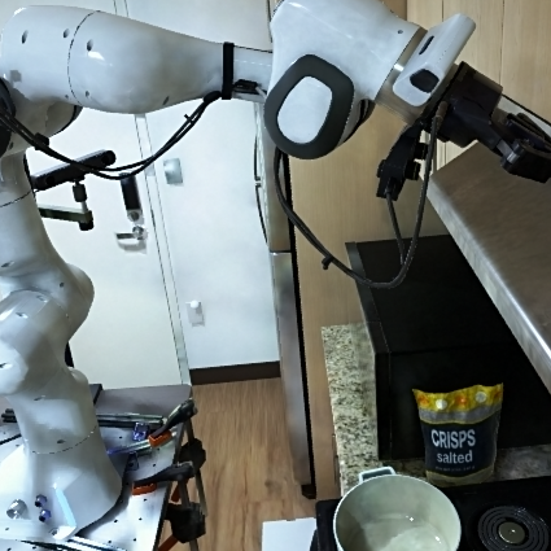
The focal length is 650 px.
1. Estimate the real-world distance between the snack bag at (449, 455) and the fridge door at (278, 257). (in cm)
91cm
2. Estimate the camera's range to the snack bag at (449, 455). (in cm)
151cm
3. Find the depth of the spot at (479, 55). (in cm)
117cm
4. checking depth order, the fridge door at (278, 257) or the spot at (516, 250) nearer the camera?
the spot at (516, 250)
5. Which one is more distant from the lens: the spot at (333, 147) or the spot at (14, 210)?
the spot at (14, 210)
